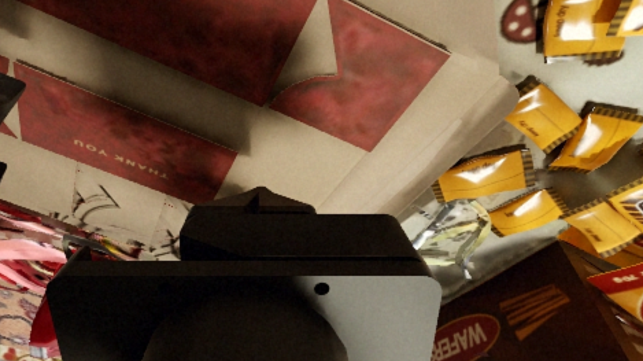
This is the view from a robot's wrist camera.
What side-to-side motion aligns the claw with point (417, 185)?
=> Compared with the fingertips, point (417, 185) sits off to the side by 9.9 centimeters right.
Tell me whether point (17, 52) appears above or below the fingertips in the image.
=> In the image, point (17, 52) is above the fingertips.
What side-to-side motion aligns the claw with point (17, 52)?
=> Compared with the fingertips, point (17, 52) sits off to the side by 13.8 centimeters left.
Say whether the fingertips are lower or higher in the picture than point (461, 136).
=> The fingertips are lower in the picture.
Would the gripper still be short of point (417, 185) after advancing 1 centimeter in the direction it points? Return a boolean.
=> true
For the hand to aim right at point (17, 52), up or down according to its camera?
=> In my own camera frame, to point at point (17, 52) I have to go up.
